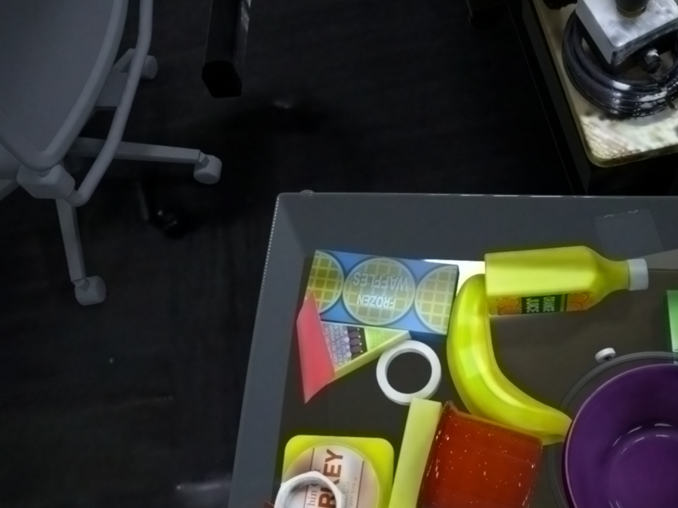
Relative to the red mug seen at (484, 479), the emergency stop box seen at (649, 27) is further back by 0.7 ft.
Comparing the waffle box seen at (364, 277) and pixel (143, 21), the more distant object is pixel (143, 21).
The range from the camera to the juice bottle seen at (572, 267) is 2.2 ft.
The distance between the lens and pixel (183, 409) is 5.5 ft.
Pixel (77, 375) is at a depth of 5.7 ft.
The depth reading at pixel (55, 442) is 5.5 ft.
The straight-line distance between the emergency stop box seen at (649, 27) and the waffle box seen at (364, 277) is 1.2 ft.
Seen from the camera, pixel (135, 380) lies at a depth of 5.6 ft.
